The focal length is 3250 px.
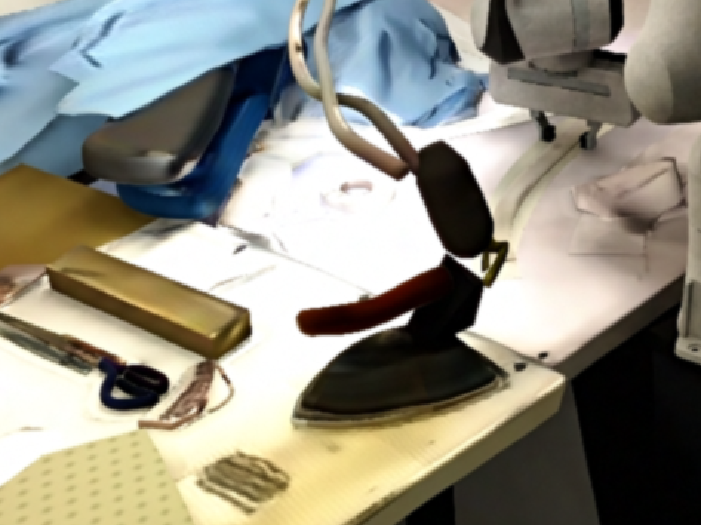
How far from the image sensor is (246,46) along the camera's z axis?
402.6cm

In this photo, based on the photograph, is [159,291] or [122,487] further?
[159,291]

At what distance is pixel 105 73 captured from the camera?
3.97 meters

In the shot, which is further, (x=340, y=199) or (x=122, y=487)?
(x=340, y=199)

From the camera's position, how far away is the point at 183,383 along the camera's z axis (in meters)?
3.52

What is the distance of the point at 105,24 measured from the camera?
405.6cm

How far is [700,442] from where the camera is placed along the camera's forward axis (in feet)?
12.02

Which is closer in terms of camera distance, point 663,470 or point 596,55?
point 663,470

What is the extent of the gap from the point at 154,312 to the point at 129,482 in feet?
1.00

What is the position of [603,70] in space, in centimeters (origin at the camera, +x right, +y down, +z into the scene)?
(31.0, -23.5, 398.7)

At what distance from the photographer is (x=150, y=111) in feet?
12.73

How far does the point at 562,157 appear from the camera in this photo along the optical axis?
405.8 cm

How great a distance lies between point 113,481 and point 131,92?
27.47 inches

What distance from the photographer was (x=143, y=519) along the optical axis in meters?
3.31

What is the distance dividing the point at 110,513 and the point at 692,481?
740 millimetres

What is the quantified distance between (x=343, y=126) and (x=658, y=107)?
34.0 cm

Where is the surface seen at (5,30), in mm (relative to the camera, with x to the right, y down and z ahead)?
(-442, -297, 4159)
